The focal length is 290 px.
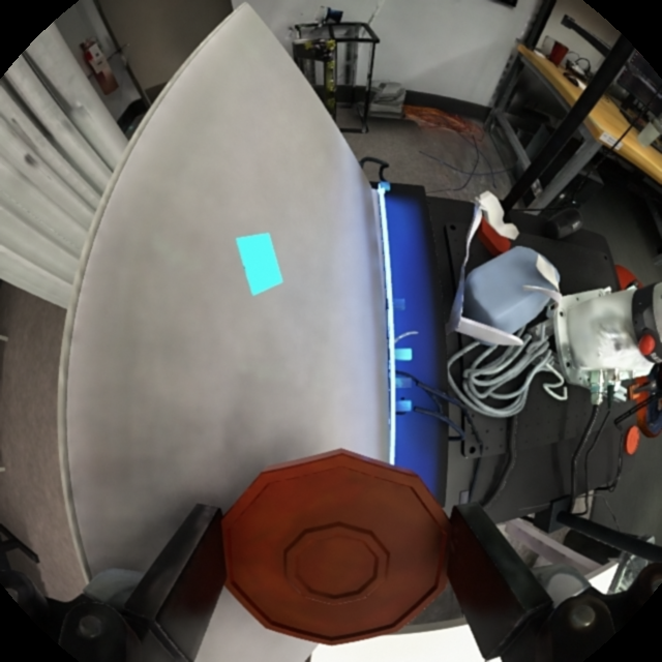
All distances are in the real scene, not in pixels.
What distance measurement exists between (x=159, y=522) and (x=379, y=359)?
0.210 meters

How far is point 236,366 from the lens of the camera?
0.290ft

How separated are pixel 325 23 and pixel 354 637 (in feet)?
6.168

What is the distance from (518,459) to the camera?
357 millimetres

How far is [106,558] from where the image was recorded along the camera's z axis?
0.035 m

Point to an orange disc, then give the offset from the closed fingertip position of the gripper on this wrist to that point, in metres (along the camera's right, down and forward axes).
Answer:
[357,524], offset (0.005, -0.007, -0.006)

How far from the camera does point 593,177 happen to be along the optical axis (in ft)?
2.919

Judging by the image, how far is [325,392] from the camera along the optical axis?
14.3 cm

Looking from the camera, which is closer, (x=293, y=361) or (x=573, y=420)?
(x=293, y=361)

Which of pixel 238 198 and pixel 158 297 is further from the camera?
pixel 238 198

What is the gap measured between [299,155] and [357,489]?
0.167 metres

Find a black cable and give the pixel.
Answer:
(578, 451)

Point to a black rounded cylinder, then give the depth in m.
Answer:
(570, 219), 0.408 m

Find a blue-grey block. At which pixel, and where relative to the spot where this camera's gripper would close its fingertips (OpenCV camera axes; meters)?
(525,290), offset (0.241, -0.104, 0.233)

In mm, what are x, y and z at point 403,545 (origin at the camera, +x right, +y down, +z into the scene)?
(18, 54, 56)

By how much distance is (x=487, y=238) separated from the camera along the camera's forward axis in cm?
41.1

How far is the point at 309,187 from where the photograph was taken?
0.155 meters

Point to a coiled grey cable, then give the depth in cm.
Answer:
[513,350], 37.2 cm

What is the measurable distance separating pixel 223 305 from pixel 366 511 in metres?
0.072

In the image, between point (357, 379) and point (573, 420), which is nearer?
point (357, 379)

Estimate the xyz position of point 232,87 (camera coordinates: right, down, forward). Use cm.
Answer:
(-4.5, -11.0, 9.1)

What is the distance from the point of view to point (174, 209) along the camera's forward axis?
2.72 inches
